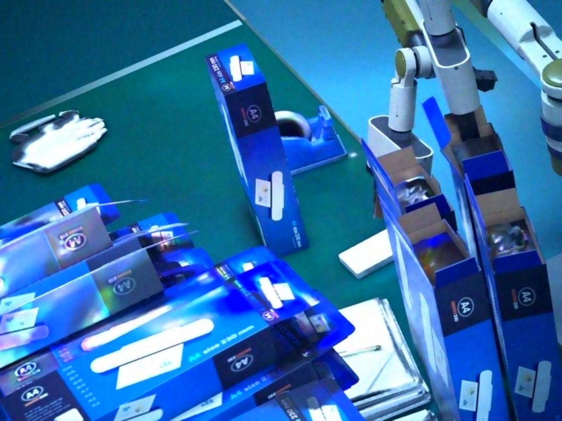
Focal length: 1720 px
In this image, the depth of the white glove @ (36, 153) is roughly 3.35 metres.
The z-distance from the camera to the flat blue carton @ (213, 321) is 2.37 metres.
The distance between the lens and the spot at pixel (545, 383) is 2.43 metres.
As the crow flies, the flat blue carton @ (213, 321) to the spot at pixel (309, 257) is 0.62 metres.
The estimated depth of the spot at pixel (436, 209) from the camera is 2.39 metres.
